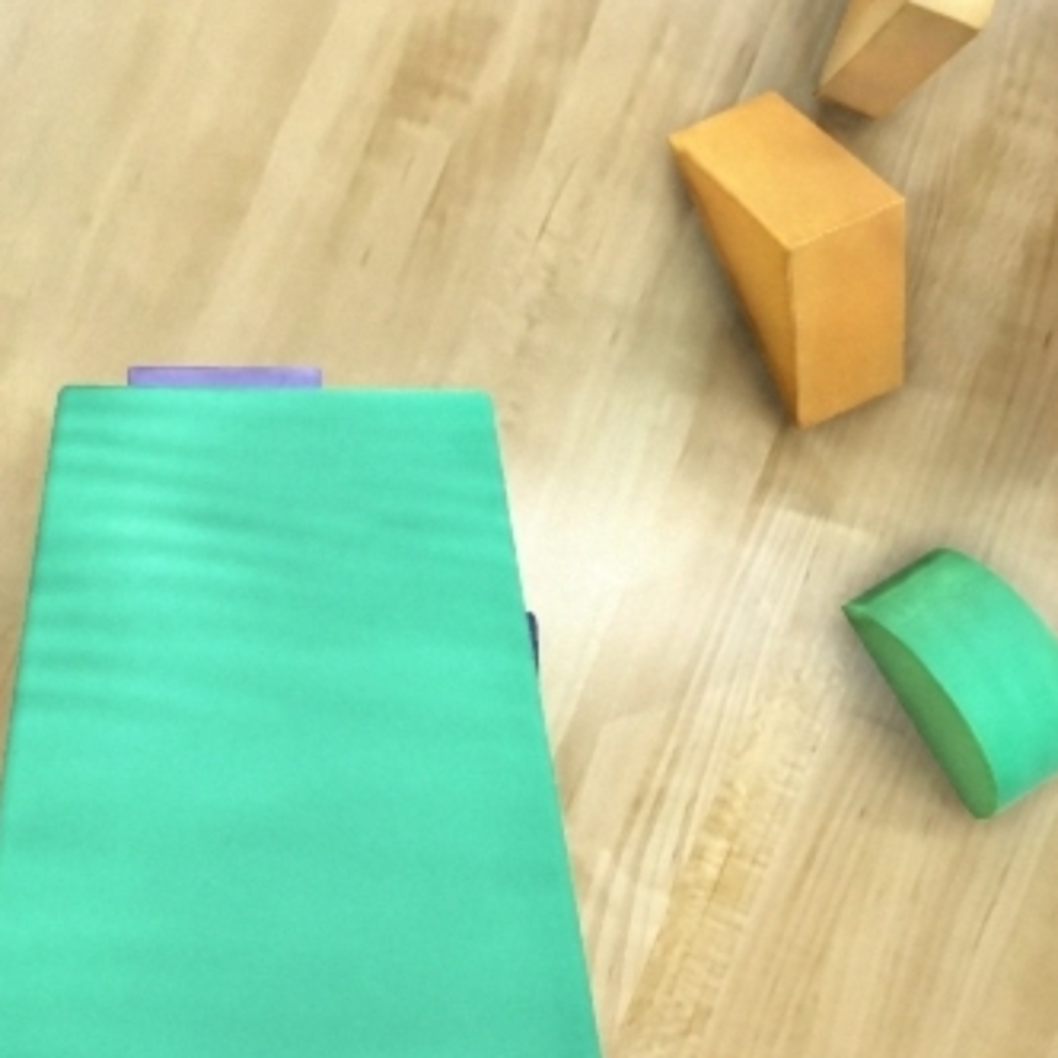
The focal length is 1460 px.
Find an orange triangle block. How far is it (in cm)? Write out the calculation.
Location: (820, 202)
Edges: (753, 99), (883, 391)
Apparent size = √((883 - 753)² + (391 - 99)²) = 320 px
True size ≈ 10.2 cm
Depth = focal length × true size / apparent size = 1460 × 10.2 / 320 = 46.5 cm
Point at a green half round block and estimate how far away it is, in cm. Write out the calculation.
Location: (976, 683)
Edges: (911, 564), (1047, 780)
Apparent size = √((1047 - 911)² + (780 - 564)²) = 255 px
True size ≈ 7.6 cm
Depth = focal length × true size / apparent size = 1460 × 7.6 / 255 = 43.5 cm
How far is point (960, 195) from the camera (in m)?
0.472
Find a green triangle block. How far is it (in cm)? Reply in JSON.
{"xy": [243, 718], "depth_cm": 9.9}
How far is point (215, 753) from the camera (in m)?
0.097
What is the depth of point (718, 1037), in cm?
46.8
